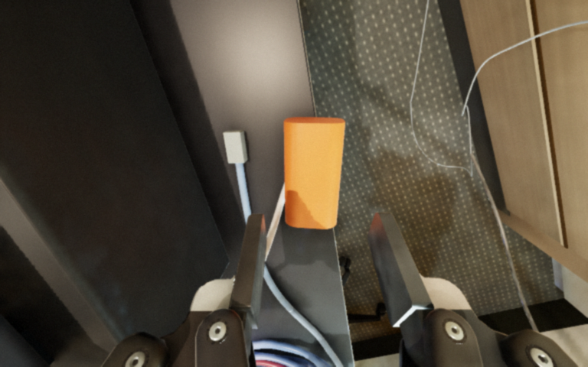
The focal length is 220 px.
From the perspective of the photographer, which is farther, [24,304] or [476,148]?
[476,148]

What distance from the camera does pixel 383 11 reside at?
702mm

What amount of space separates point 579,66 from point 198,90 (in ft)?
2.073

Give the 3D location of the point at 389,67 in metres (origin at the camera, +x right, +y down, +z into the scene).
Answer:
(0.325, -0.395, 0.758)

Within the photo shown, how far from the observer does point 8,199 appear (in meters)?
0.066

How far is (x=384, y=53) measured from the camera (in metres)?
0.745

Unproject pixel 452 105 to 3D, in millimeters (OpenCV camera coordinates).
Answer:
(555, -273, 781)

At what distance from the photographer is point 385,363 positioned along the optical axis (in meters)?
1.034

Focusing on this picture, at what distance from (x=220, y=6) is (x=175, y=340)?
0.516 ft

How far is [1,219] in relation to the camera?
6.9 centimetres

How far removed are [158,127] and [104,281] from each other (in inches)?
3.14

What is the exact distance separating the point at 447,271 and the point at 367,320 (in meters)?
0.452

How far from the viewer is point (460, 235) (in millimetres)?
968

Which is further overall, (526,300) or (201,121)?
(526,300)

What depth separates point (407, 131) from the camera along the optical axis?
32.64 inches

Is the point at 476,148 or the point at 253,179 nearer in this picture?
the point at 253,179

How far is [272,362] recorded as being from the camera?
0.748 feet

